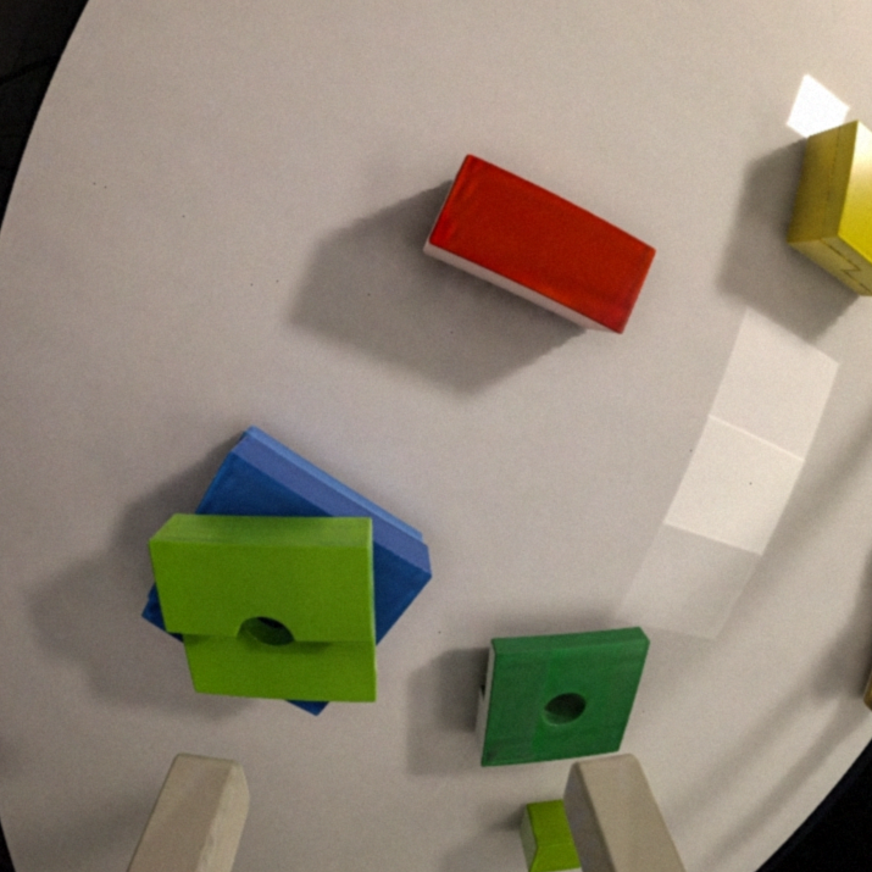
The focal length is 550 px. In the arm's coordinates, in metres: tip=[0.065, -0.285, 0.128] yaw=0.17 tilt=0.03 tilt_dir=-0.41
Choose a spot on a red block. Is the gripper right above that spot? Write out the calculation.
Red block: pixel (504, 207)
Going straight down, the gripper lands at: (400, 608)
Error right in the picture ≈ 0.028 m
Error up in the picture ≈ 0.134 m
Picture right, in the arm's axes = (cos(yaw), sin(yaw)) = (cos(0.17), sin(0.17)) = (0.986, 0.169)
Picture up, in the arm's axes = (-sin(yaw), cos(yaw)) = (-0.169, 0.986)
Move = error right × picture right + error up × picture up = 0.028 × (0.986, 0.169) + 0.134 × (-0.169, 0.986) = (0.005, 0.137) m
Goal = tip + move = (0.065, -0.285) + (0.005, 0.137) = (0.070, -0.148) m
Distance to move = √(0.005² + 0.137²) = 0.137 m
Lined up (within 0.02 m)? 0.137 ≥ 0.02, so no
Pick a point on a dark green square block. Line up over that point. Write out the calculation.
Dark green square block: pixel (542, 711)
Going straight down, the gripper lands at: (400, 608)
Error right in the picture ≈ 0.052 m
Error up in the picture ≈ -0.037 m
Picture right, in the arm's axes = (cos(yaw), sin(yaw)) = (cos(0.17), sin(0.17)) = (0.986, 0.169)
Picture up, in the arm's axes = (-sin(yaw), cos(yaw)) = (-0.169, 0.986)
Move = error right × picture right + error up × picture up = 0.052 × (0.986, 0.169) + (-0.037) × (-0.169, 0.986) = (0.058, -0.028) m
Goal = tip + move = (0.065, -0.285) + (0.058, -0.028) = (0.123, -0.313) m
Distance to move = √(0.058² + (-0.028)²) = 0.064 m
Lined up already (within 0.02 m)? 0.064 ≥ 0.02, so no
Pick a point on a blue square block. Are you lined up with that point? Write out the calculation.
Blue square block: pixel (250, 468)
Going straight down, the gripper lands at: (400, 608)
Error right in the picture ≈ -0.042 m
Error up in the picture ≈ 0.064 m
Picture right, in the arm's axes = (cos(yaw), sin(yaw)) = (cos(0.17), sin(0.17)) = (0.986, 0.169)
Picture up, in the arm's axes = (-sin(yaw), cos(yaw)) = (-0.169, 0.986)
Move = error right × picture right + error up × picture up = -0.042 × (0.986, 0.169) + 0.064 × (-0.169, 0.986) = (-0.052, 0.056) m
Goal = tip + move = (0.065, -0.285) + (-0.052, 0.056) = (0.013, -0.229) m
Distance to move = √((-0.052)² + 0.056²) = 0.076 m
Lined up (within 0.02 m)? 0.076 ≥ 0.02, so no
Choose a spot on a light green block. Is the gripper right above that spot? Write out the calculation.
Light green block: pixel (331, 625)
Going straight down, the gripper lands at: (400, 608)
Error right in the picture ≈ -0.019 m
Error up in the picture ≈ 0.027 m (measured in the arm's xy plane; from this camera angle, the point appears below the landing spot)
Picture right, in the arm's axes = (cos(yaw), sin(yaw)) = (cos(0.17), sin(0.17)) = (0.986, 0.169)
Picture up, in the arm's axes = (-sin(yaw), cos(yaw)) = (-0.169, 0.986)
Move = error right × picture right + error up × picture up = -0.019 × (0.986, 0.169) + 0.027 × (-0.169, 0.986) = (-0.023, 0.023) m
Goal = tip + move = (0.065, -0.285) + (-0.023, 0.023) = (0.042, -0.262) m
Distance to move = √((-0.023)² + 0.023²) = 0.033 m
Lined up (within 0.02 m)? 0.033 ≥ 0.02, so no
